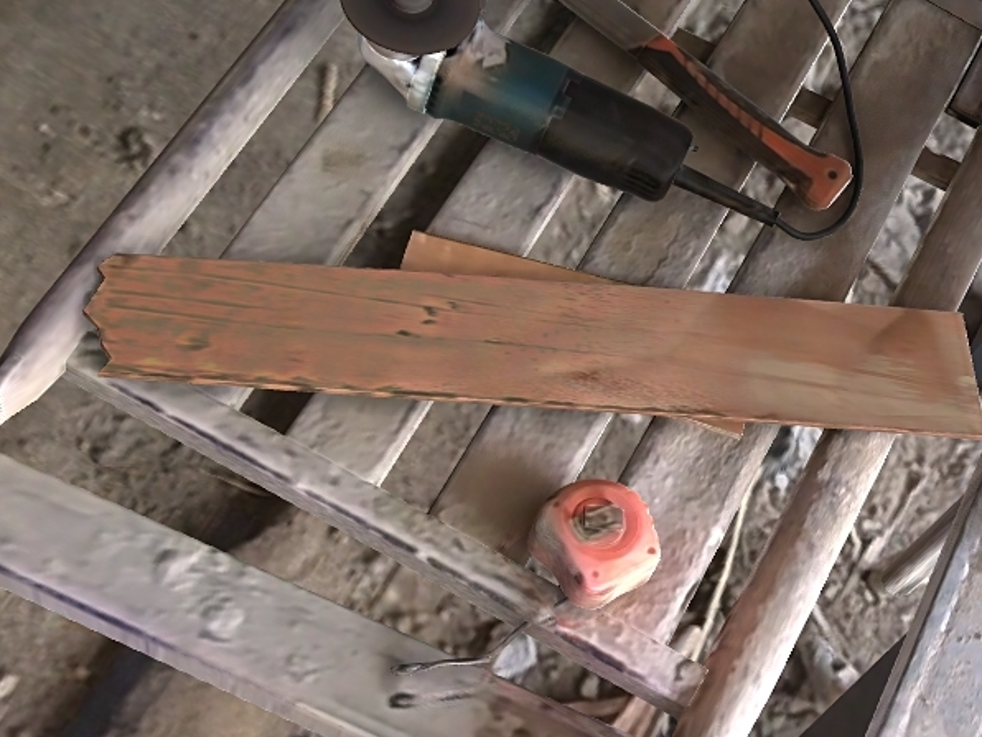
Measure the width of the orange tape measure from the image.
Answer: ~73 mm.
So how long's the long reddish-brown wooden plank?
Answer: ~596 mm.
how far apart the long reddish-brown wooden plank at column 427, row 356 and the black power cord at column 847, row 81
Answer: ~411 mm.
